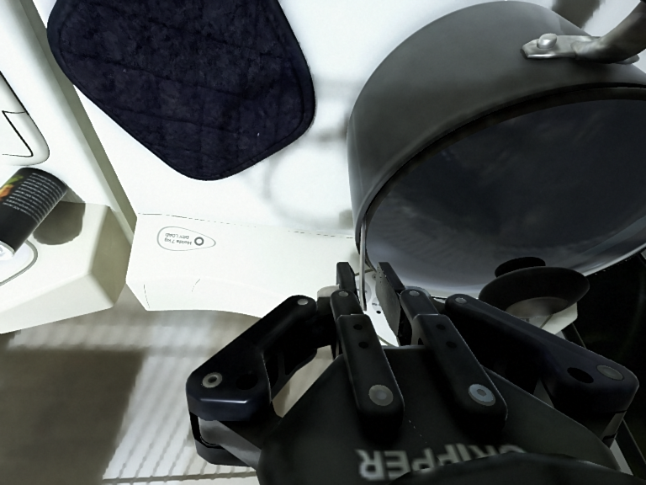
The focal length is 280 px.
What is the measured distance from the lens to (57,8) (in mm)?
176

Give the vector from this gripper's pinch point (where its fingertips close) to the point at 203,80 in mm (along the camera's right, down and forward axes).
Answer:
(-112, -142, 37)

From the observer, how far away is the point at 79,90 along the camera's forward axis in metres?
0.218

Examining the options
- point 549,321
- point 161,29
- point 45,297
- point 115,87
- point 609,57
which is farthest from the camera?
point 549,321

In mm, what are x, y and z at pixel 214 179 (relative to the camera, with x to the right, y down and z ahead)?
(-113, -66, 295)

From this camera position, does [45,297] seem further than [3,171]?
Yes

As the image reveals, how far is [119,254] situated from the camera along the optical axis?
1.252 ft

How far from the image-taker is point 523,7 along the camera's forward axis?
0.164m

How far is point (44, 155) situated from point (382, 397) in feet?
1.198

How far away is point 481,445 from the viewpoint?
65 mm

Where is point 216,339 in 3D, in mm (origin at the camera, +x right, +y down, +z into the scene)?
(-234, 214, 618)

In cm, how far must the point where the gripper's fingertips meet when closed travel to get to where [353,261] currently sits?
21.9

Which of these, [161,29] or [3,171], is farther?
[3,171]

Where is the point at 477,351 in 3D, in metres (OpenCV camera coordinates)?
(0.067, 0.048, 0.123)

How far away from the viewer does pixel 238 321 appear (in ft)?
2.129

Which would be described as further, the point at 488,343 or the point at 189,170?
the point at 189,170

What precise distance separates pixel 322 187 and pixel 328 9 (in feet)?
0.528

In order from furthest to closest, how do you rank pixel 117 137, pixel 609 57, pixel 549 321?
1. pixel 549 321
2. pixel 117 137
3. pixel 609 57

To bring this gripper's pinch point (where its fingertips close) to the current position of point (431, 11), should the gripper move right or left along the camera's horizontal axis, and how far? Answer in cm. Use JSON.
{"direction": "right", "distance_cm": 4.9}

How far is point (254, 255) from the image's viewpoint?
14.22 inches

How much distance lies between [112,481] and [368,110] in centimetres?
67.5

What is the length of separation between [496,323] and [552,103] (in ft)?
0.307

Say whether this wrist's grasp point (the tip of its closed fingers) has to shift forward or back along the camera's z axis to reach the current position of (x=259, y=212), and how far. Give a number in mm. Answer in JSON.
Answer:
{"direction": "forward", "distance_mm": 180}

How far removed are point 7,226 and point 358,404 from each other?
0.347 meters

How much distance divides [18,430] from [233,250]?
20.62 inches

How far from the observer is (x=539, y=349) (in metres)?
0.094

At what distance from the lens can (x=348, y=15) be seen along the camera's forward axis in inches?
7.41
